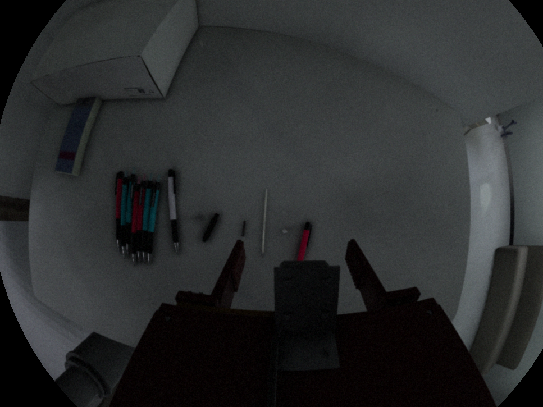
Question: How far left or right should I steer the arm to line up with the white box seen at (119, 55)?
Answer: Left by 9.5 in.

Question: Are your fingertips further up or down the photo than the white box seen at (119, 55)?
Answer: Down.

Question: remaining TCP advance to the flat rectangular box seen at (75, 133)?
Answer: ~4.1 in.

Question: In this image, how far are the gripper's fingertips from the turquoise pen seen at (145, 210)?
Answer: ~9.7 in.

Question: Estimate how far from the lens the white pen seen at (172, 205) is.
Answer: ~10.9 in.

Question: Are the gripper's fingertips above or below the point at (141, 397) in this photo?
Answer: Above.

